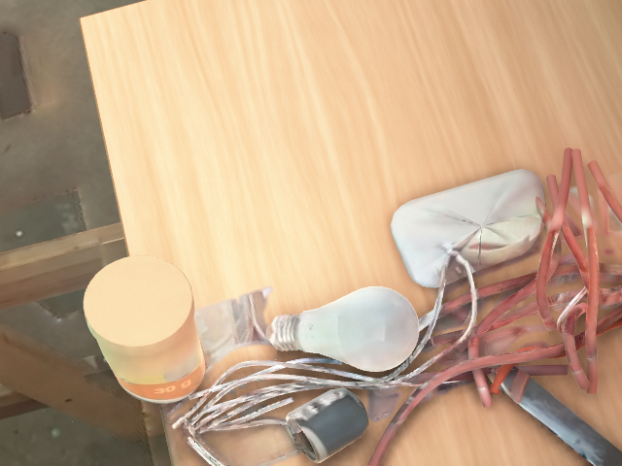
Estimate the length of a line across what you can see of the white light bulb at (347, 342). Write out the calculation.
Actual size: about 4.8 cm
Opposite edges: (333, 301), (355, 366)
Apparent size = sqrt((355 - 333)^2 + (366 - 301)^2) = 69 px
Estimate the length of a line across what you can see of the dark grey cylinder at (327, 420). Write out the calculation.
Actual size: about 3.8 cm
Opposite edges: (314, 399), (344, 447)
Apparent size = sqrt((344 - 314)^2 + (447 - 399)^2) = 57 px
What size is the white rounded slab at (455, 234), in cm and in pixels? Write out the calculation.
Actual size: about 10.5 cm
Opposite edges: (399, 251), (537, 210)
Apparent size = sqrt((537 - 399)^2 + (251 - 210)^2) = 144 px
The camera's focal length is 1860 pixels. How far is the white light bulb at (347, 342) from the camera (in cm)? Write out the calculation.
Distance from the camera = focal length * actual size / apparent size = 1860 * 4.8 / 69 = 129.4 cm
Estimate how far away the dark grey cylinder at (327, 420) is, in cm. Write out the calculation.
Distance from the camera = focal length * actual size / apparent size = 1860 * 3.8 / 57 = 124.0 cm
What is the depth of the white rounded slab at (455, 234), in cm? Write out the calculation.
Distance from the camera = focal length * actual size / apparent size = 1860 * 10.5 / 144 = 135.6 cm
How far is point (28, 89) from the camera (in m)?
2.39
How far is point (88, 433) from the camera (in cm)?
212.2
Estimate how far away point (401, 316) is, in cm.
127.1
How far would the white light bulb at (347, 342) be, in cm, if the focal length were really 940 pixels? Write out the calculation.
Distance from the camera = focal length * actual size / apparent size = 940 * 4.8 / 69 = 65.4 cm
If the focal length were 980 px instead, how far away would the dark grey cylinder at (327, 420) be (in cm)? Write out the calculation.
Distance from the camera = focal length * actual size / apparent size = 980 * 3.8 / 57 = 65.3 cm
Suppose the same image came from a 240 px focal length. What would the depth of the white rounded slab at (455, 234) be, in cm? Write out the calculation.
Distance from the camera = focal length * actual size / apparent size = 240 * 10.5 / 144 = 17.5 cm
